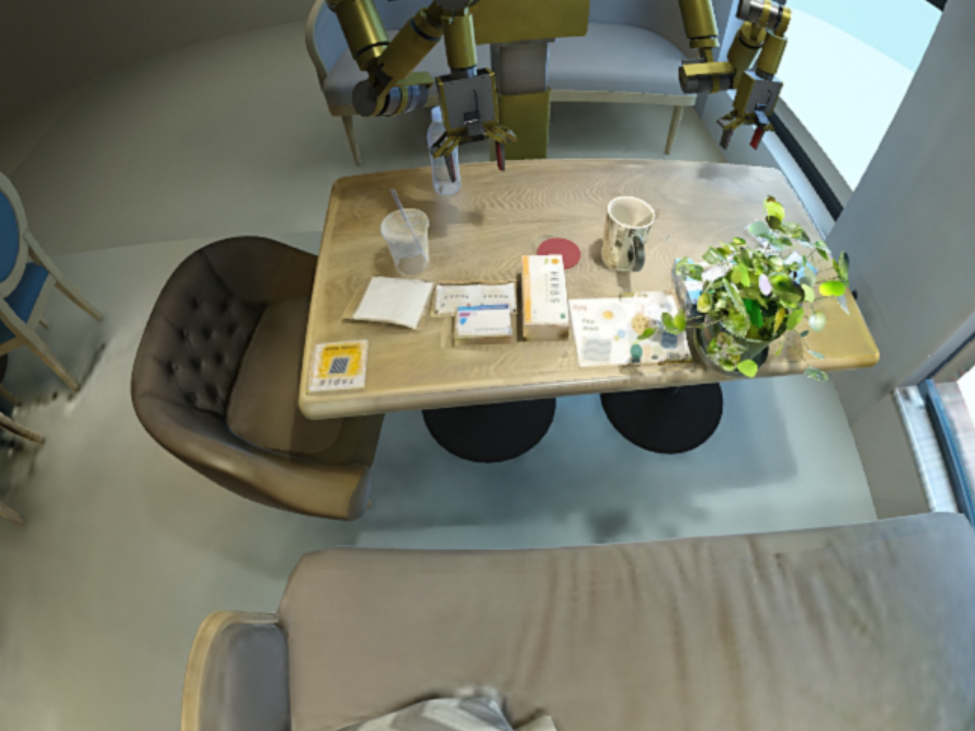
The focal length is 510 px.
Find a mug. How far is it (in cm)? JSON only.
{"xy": [628, 248], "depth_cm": 92.4}
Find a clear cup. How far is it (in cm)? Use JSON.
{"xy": [395, 228], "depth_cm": 89.5}
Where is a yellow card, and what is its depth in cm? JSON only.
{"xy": [348, 375], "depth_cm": 88.0}
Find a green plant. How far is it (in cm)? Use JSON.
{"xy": [721, 331], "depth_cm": 81.0}
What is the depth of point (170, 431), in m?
0.898
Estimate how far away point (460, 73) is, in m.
0.703
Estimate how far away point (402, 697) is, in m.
0.807
